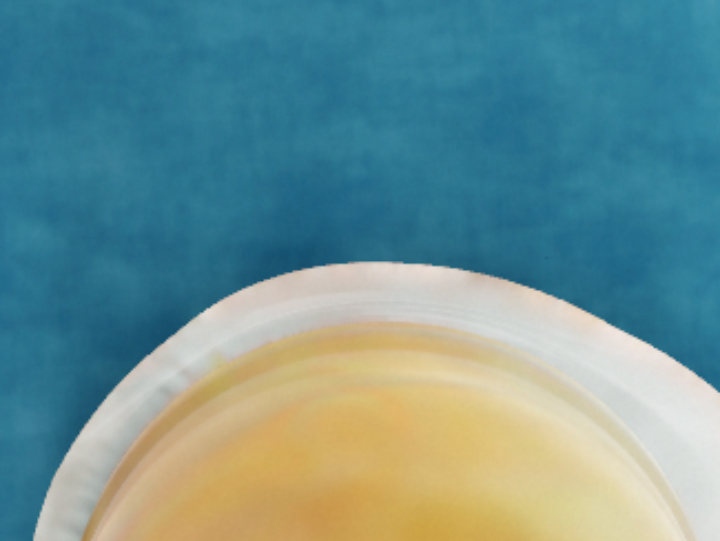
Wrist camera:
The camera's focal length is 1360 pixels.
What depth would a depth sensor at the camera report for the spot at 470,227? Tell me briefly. Roughly 201 mm.
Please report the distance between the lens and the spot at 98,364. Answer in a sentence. That's 204 mm.
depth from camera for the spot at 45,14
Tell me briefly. Roughly 197 mm.
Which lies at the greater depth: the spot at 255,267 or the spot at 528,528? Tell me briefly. the spot at 255,267
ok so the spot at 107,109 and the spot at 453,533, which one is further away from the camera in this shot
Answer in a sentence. It's the spot at 107,109.
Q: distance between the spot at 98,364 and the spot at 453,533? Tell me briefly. 98 mm
